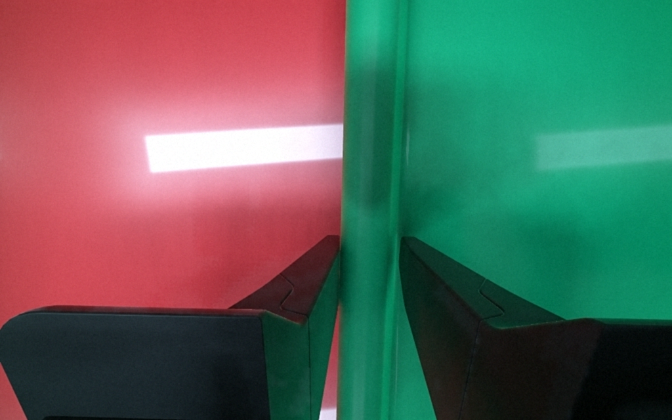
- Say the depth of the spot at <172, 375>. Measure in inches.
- Around 1.5 in
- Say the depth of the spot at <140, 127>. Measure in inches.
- Around 5.8 in
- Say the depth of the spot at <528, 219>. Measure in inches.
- Around 4.8 in
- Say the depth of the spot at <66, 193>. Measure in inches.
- Around 5.8 in
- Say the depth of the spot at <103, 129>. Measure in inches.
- Around 5.7 in
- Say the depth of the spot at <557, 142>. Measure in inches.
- Around 4.7 in
